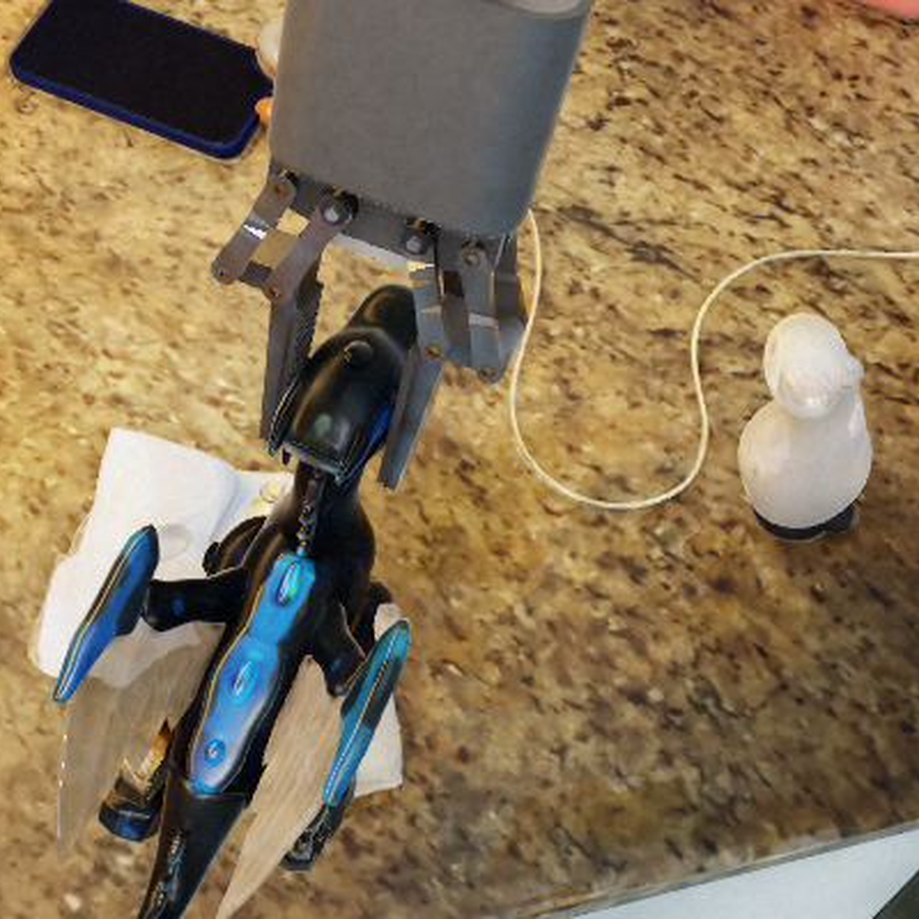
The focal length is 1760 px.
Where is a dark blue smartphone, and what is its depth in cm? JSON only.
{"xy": [219, 88], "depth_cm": 99.3}
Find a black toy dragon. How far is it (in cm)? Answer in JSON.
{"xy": [187, 747], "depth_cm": 66.3}
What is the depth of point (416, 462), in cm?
89.1
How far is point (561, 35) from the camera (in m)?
0.508
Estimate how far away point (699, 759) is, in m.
0.819
